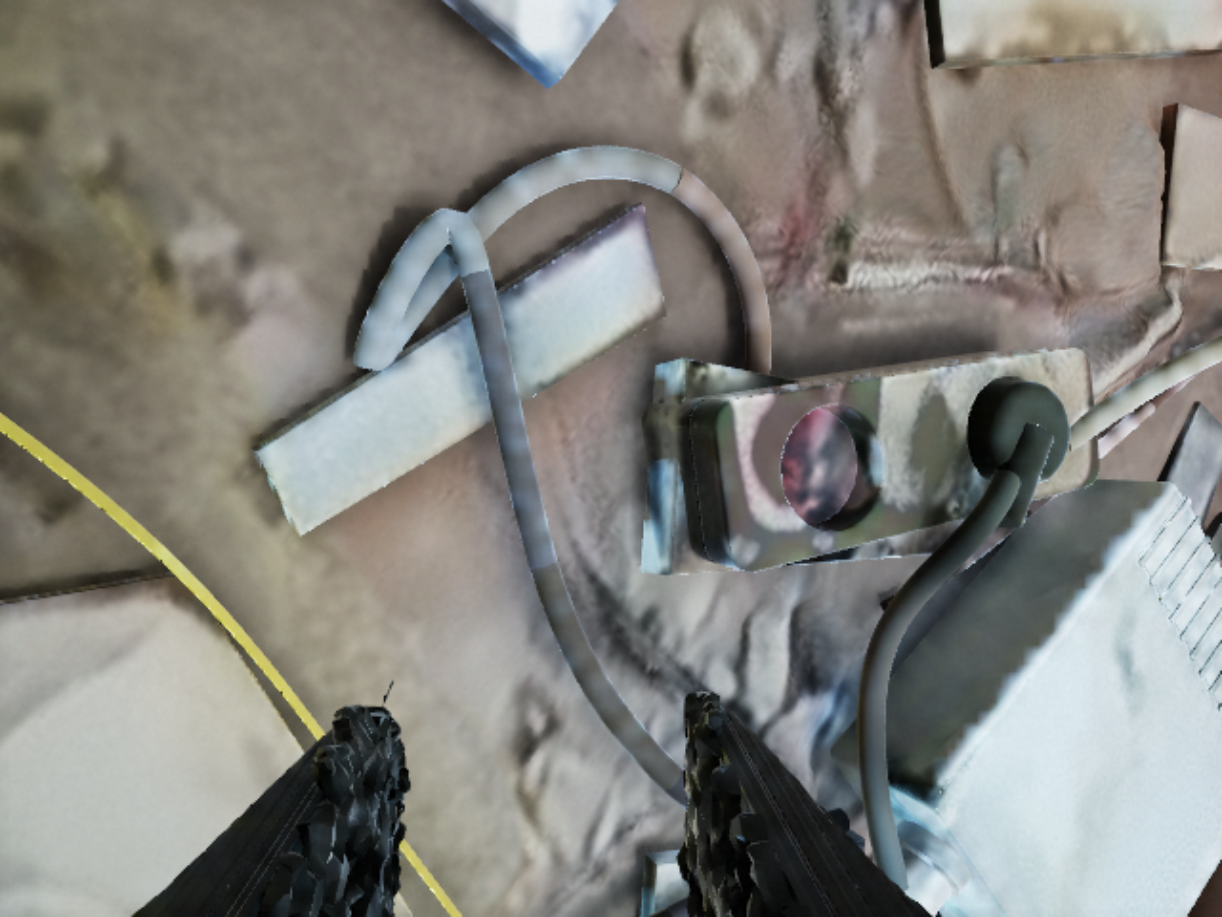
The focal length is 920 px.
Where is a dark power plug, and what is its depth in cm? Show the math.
Location: (1030, 415)
Opposite edges: (1017, 380), (1017, 529)
Apparent span = 529 - 380 = 149 px
Physical span ~ 4.9 cm
Distance from the camera = focal length * physical span / apparent span = 920 * 4.9 / 149 = 30.3 cm
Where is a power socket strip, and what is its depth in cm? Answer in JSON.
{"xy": [726, 495], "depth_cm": 25.7}
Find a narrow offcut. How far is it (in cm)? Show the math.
Location: (436, 398)
Opposite edges: (357, 380), (411, 469)
Apparent span = sqrt((411 - 357)**2 + (469 - 380)**2) = 104 px
Physical span ~ 2.8 cm
Distance from the camera = focal length * physical span / apparent span = 920 * 2.8 / 104 = 24.8 cm
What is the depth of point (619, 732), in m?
0.269
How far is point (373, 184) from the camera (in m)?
0.253
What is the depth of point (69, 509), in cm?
22.1
